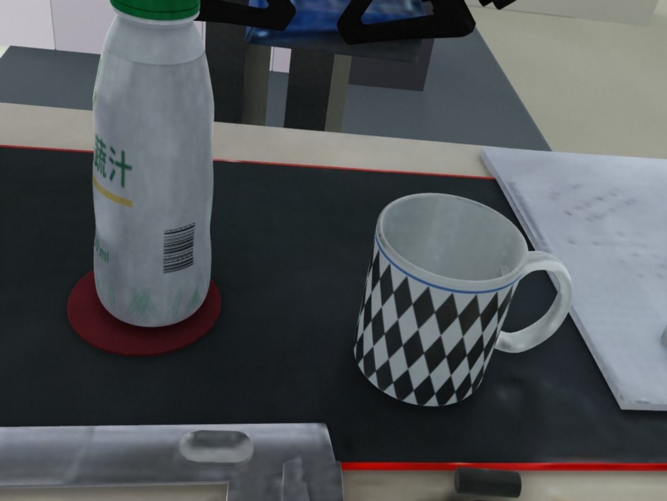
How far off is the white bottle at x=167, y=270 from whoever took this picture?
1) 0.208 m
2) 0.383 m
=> 2
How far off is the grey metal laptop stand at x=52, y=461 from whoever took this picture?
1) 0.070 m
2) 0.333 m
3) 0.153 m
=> 2
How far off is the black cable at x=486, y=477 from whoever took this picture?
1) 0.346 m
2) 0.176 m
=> 1
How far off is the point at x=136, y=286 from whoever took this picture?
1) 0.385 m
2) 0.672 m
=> 1
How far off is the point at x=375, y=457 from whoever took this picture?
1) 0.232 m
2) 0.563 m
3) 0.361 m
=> 3
